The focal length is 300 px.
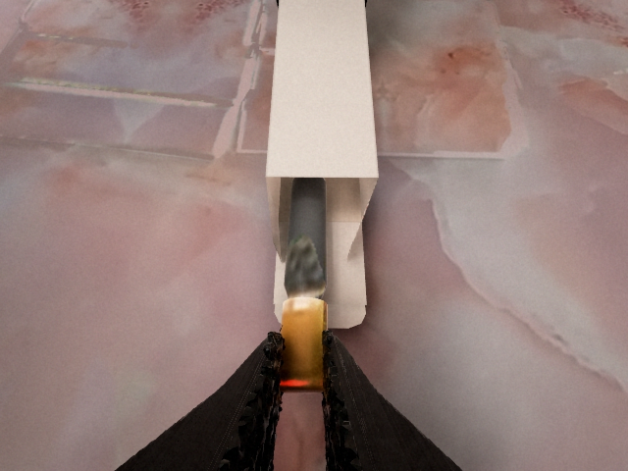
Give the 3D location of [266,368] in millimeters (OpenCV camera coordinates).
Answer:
(-11, 31, 69)

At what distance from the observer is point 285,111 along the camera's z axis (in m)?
0.116

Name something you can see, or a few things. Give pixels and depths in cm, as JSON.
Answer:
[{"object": "roll-on bottle", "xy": [304, 203], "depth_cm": 12.3}]

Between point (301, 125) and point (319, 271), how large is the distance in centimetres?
5.6

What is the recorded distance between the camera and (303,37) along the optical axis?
5.12 inches

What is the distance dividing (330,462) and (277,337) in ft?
0.107

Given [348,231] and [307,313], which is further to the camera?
[348,231]

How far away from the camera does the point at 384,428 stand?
0.157 feet

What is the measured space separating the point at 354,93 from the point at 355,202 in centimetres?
4.9

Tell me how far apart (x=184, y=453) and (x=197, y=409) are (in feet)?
0.035

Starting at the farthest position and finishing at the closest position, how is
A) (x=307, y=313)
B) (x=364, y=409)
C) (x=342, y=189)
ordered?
(x=342, y=189), (x=307, y=313), (x=364, y=409)

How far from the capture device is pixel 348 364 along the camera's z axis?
7.1 cm

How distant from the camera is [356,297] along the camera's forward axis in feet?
0.422

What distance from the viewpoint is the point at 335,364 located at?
2.81 inches

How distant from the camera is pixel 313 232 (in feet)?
0.380

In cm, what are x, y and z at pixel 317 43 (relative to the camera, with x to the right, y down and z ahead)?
(0.1, -8.3, 12.9)

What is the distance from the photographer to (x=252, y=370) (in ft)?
0.223

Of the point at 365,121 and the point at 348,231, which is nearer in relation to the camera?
the point at 365,121
